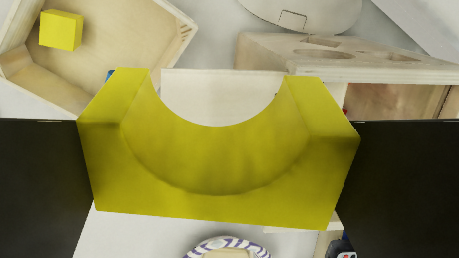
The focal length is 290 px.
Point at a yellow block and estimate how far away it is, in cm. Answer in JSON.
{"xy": [260, 165], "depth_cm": 7.2}
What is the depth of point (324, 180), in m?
0.064
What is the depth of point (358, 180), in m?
0.062
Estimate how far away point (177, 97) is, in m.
0.192
